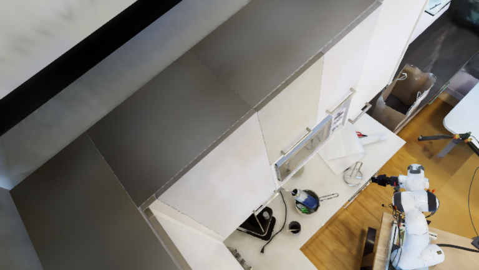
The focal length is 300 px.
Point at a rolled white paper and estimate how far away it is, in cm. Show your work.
Pixel: (380, 135)
Endpoints: (360, 141), (385, 135)
Size in pixels = √((385 - 360)² + (141 - 135)²) = 26 px
Real size ≈ 19.0 cm
Depth = focal length × real size / size in pixels = 300 × 19.0 / 26 = 219.2 cm
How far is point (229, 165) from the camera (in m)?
1.031
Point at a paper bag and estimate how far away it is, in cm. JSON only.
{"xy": [418, 85], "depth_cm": 248.3}
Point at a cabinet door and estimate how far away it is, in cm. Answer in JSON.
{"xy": [289, 125], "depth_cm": 116.1}
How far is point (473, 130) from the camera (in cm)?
230.8
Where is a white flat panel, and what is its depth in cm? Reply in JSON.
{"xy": [185, 248], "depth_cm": 84.1}
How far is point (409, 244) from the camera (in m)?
1.631
